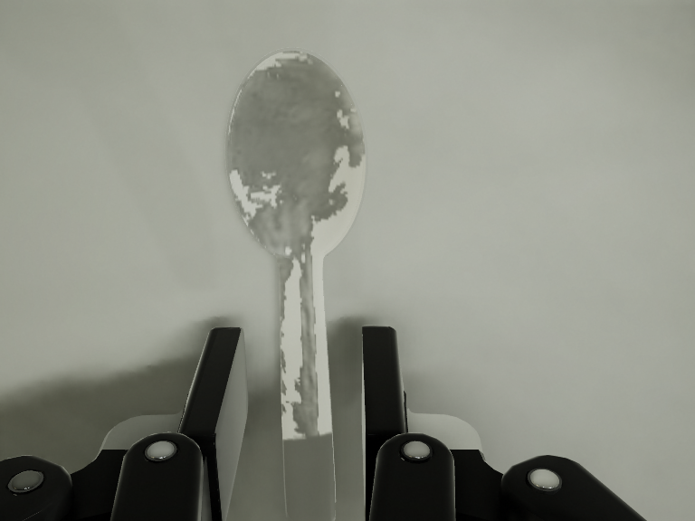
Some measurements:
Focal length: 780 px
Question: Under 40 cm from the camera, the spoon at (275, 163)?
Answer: Yep

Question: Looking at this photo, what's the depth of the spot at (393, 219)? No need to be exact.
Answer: The distance between the lens and the spot at (393, 219) is 16 cm.

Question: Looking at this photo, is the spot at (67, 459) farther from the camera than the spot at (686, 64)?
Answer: Yep

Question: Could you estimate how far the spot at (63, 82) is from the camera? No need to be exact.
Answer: By my estimate, the spot at (63, 82) is 15 cm from the camera.

